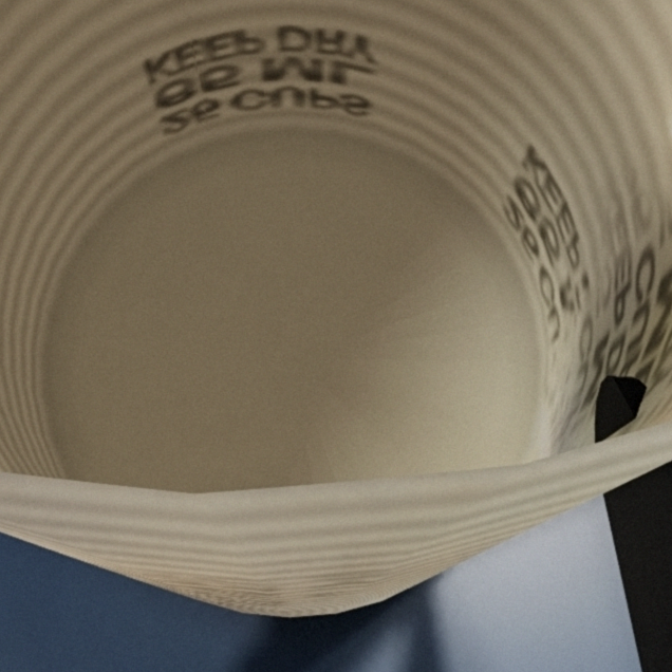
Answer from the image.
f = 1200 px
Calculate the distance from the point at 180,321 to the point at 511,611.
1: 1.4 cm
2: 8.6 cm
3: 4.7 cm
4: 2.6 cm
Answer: 3
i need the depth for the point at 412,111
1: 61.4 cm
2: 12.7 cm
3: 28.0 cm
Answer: 2
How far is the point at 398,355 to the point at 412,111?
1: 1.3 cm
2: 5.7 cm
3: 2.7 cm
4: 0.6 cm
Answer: 3
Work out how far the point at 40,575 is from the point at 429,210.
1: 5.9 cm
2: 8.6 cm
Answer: 1
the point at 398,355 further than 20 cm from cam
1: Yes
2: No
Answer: 2
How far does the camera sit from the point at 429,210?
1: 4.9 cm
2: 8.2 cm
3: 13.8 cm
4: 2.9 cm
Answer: 3
